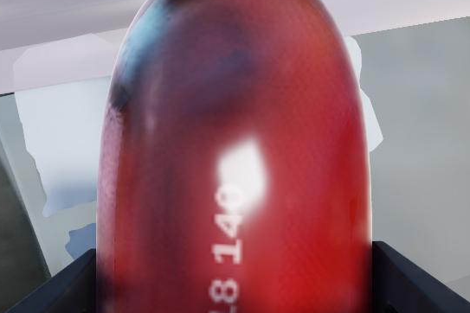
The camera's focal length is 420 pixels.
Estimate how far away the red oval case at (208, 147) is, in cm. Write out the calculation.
Real size ≈ 6.2 cm
Edges: (100, 147), (368, 147)
Apparent size = 368 - 100 = 268 px
Distance = focal length × real size / apparent size = 420 × 6.2 / 268 = 9.7 cm
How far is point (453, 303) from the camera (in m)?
0.08
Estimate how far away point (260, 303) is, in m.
0.09
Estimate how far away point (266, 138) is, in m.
0.09
